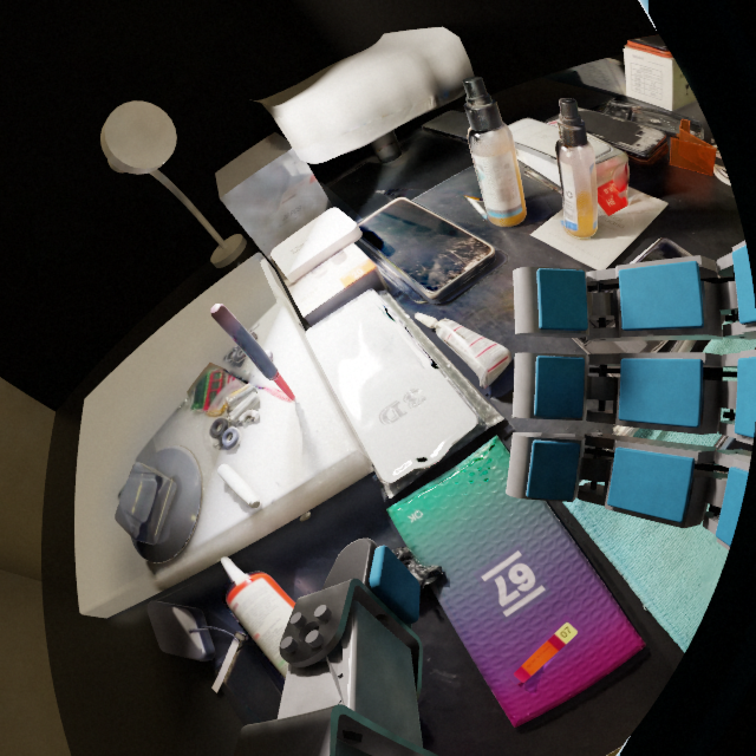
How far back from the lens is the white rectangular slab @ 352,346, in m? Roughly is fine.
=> 0.30m
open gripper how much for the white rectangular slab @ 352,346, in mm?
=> 75mm
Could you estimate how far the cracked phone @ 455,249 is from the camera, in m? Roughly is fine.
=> 0.33m
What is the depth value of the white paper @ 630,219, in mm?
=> 278mm
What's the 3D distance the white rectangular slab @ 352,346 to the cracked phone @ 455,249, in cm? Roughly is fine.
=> 13cm
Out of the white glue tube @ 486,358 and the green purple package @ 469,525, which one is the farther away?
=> the white glue tube
